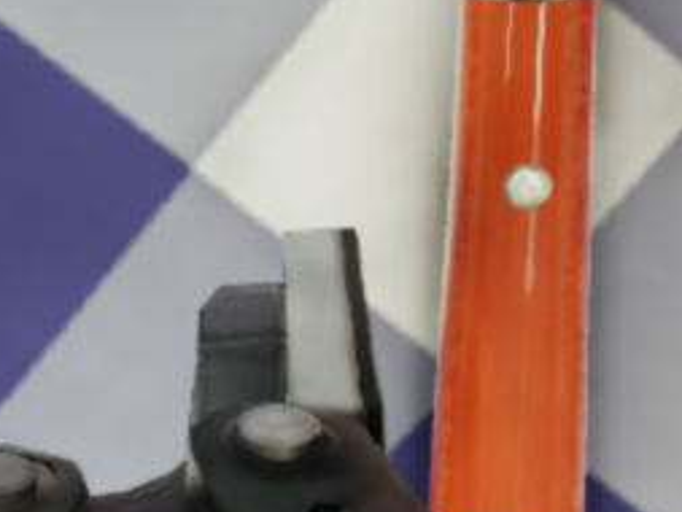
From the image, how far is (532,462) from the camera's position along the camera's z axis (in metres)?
0.211

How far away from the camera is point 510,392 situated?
0.208 metres

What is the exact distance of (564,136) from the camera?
0.654 ft

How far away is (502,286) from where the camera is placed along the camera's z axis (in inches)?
8.04

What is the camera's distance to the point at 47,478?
118mm

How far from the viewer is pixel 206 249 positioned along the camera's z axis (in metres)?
0.214

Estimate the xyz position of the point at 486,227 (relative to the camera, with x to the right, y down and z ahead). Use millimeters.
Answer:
(15, -3, 202)

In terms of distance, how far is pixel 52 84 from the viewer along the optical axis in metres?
0.205

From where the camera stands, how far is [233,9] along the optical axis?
0.668 ft

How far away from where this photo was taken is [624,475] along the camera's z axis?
22.8 centimetres
